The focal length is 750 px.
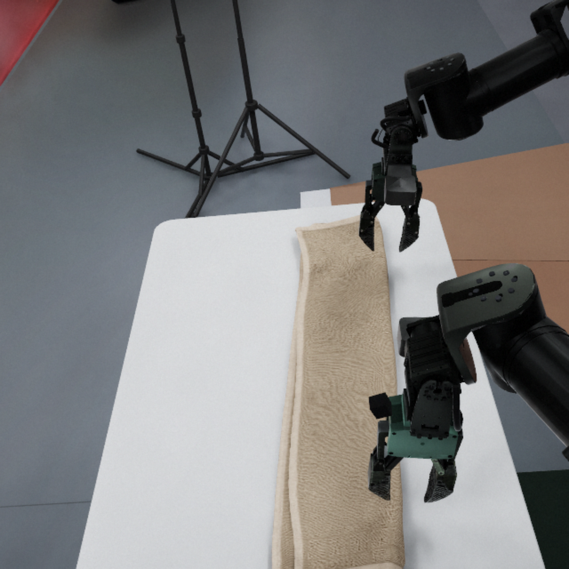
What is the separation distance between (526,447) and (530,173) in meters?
1.39

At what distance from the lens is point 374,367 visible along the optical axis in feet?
3.92

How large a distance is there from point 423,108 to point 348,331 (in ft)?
1.27

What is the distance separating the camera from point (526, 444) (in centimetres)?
200.8

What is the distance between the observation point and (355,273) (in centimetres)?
139.0

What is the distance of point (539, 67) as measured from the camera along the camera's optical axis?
117.4 cm

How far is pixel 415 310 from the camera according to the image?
4.304ft

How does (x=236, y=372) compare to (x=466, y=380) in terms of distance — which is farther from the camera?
(x=236, y=372)

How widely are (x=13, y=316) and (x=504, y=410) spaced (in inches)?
67.91

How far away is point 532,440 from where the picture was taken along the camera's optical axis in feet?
6.62

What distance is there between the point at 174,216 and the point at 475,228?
1208 millimetres

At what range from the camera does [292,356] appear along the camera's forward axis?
1.24 metres

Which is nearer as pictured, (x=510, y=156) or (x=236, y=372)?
(x=236, y=372)

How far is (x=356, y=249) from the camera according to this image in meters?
1.44

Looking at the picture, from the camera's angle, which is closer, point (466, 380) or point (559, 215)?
point (466, 380)

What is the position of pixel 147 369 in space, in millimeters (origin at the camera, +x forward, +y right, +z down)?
(1264, -232, 144)

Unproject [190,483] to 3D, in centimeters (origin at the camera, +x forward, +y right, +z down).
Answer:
(107.1, -13.4, 28.5)
